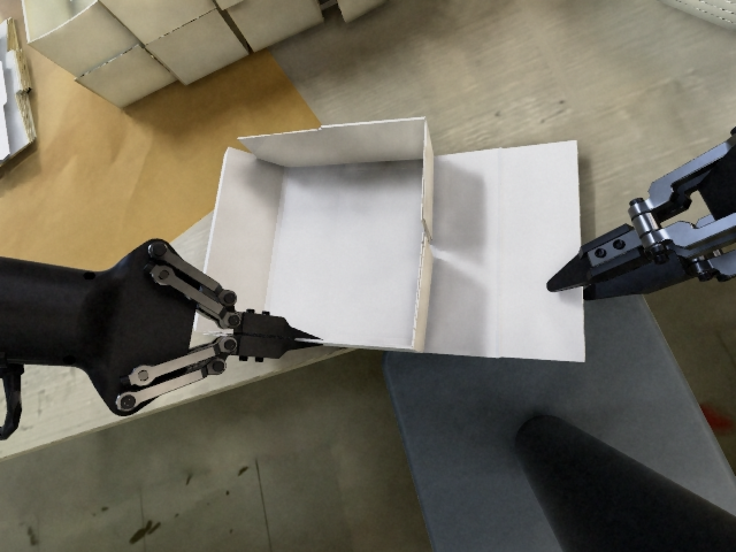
I want the one farther from the camera, the point at [284, 29] or the point at [681, 147].
point at [284, 29]
I want the one farther from the camera, the box located at [209, 51] or the point at [728, 526].
box located at [209, 51]
I want the one farther from the camera, the point at [531, 462] or the point at [579, 244].
point at [531, 462]
I want the one farther from the camera, the point at [282, 386] or the point at [475, 165].
point at [282, 386]
If you stretched a string from the point at [284, 29] straight to the point at [282, 386], how long would it be, in cm? Digits only.
104.0
